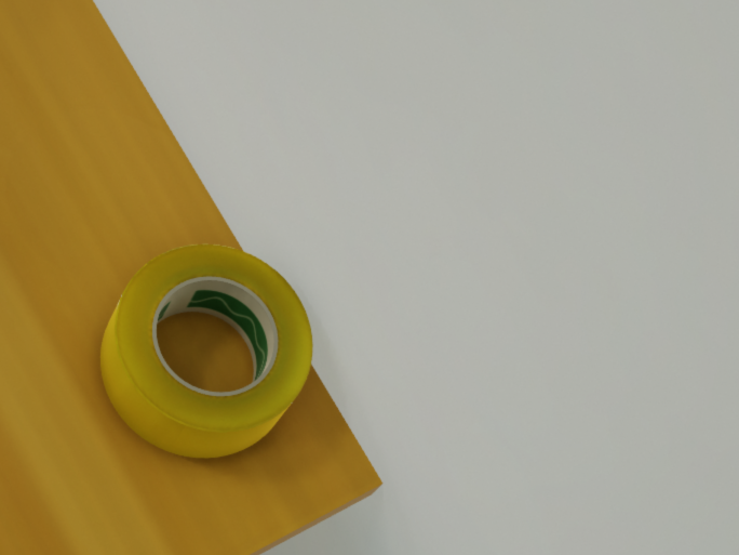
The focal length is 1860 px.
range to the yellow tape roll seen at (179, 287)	119.4 centimeters
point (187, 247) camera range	120.7 centimeters
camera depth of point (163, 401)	115.9 centimeters
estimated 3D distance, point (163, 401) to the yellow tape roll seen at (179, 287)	8.0 centimeters
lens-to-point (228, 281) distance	120.6 centimeters
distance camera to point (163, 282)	119.2 centimeters
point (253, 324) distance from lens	122.9 centimeters
